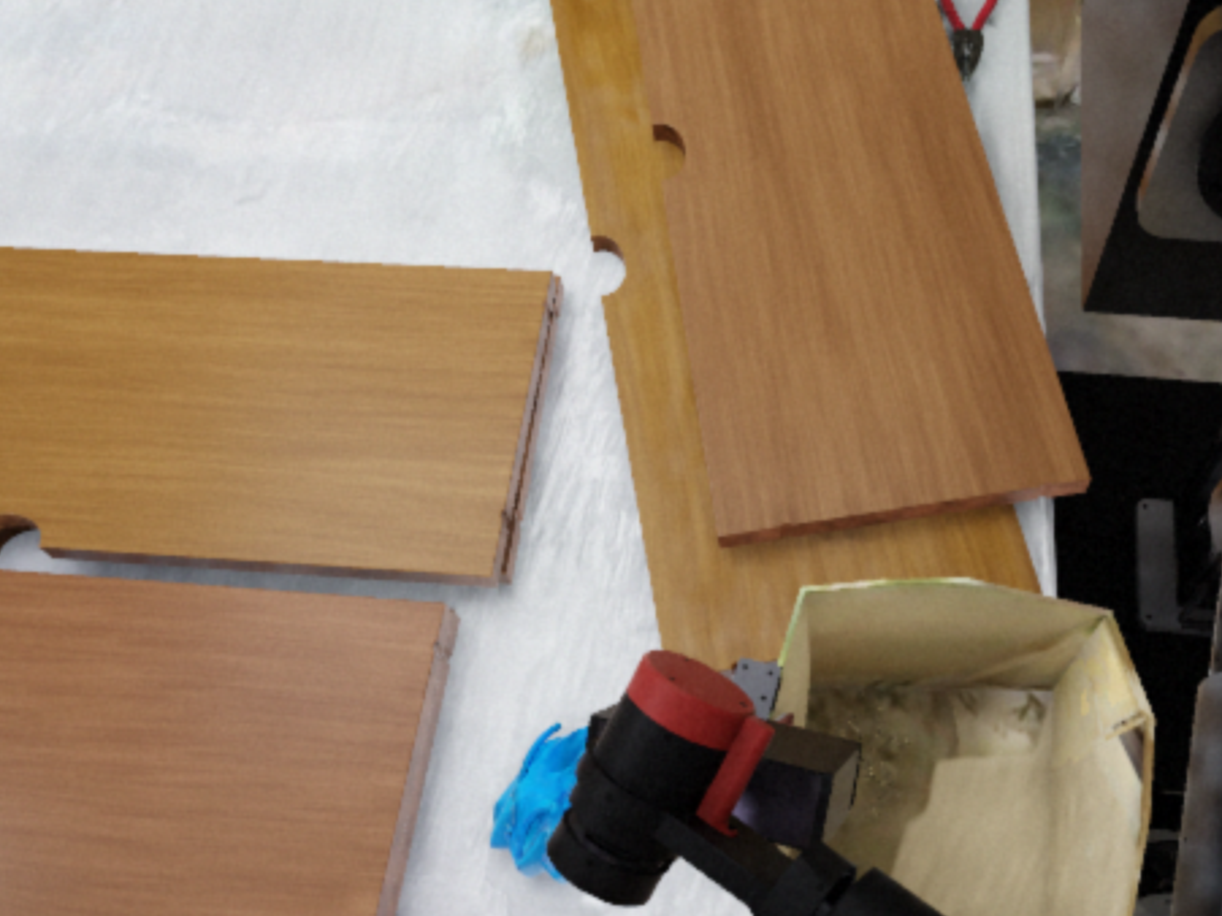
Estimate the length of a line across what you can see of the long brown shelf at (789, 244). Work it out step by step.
Physical size ≈ 31.5 cm
Opposite edges: (674, 263), (1002, 211)
Size in pixels = sqrt((1002 - 674)^2 + (263 - 211)^2) = 332 px
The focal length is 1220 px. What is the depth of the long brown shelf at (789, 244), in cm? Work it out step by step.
Depth = focal length * physical size / size in pixels = 1220 * 31.5 / 332 = 115.8 cm
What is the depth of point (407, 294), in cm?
114.9
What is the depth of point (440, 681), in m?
1.005
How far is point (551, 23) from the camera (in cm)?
137.6
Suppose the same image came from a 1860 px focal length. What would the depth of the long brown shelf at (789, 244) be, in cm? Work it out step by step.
Depth = focal length * physical size / size in pixels = 1860 * 31.5 / 332 = 176.5 cm
